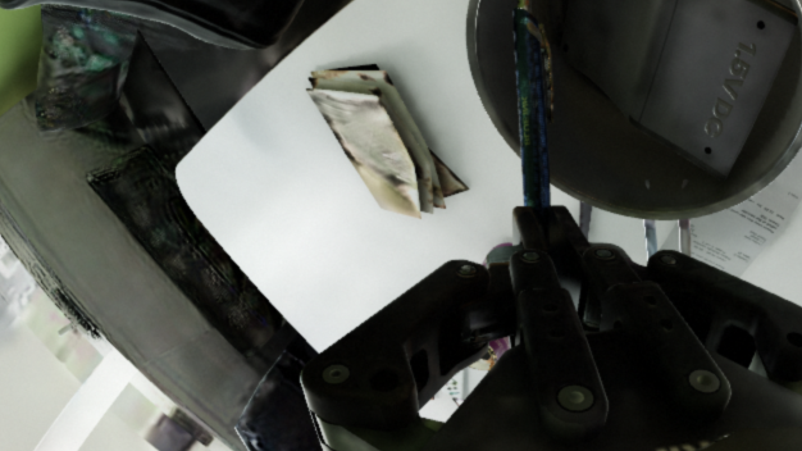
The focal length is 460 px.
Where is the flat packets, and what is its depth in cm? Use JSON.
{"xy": [351, 77], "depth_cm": 40.7}
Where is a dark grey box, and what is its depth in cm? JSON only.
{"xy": [674, 39], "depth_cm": 19.9}
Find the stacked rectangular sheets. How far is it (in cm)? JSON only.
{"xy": [392, 180], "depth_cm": 46.0}
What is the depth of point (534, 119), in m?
0.165
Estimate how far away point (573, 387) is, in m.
0.074
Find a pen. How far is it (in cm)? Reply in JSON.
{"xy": [533, 132], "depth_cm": 16.6}
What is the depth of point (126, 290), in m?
1.293
